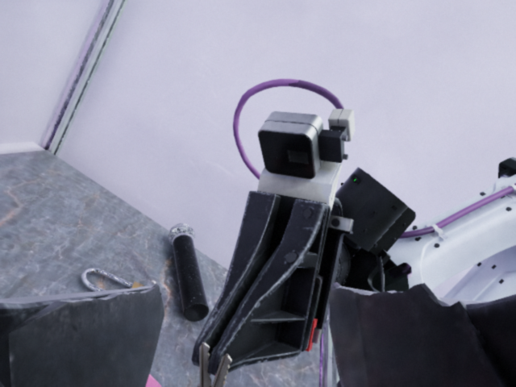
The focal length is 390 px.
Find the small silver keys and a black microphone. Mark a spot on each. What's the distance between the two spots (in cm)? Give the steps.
Small silver keys: pixel (204, 373), depth ≈ 20.2 cm
Black microphone: pixel (184, 231), depth ≈ 75.0 cm
Offset across the image ≈ 11.5 cm
Depth offset = 75.0 - 20.2 = 54.8 cm
Distance = √(offset across the image² + depth offset²) = √(11.5² + 54.8²) = 56.0 cm
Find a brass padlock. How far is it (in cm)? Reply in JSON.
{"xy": [104, 272], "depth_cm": 57.3}
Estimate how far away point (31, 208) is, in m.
0.633
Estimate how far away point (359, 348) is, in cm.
7.9
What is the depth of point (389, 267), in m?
0.382
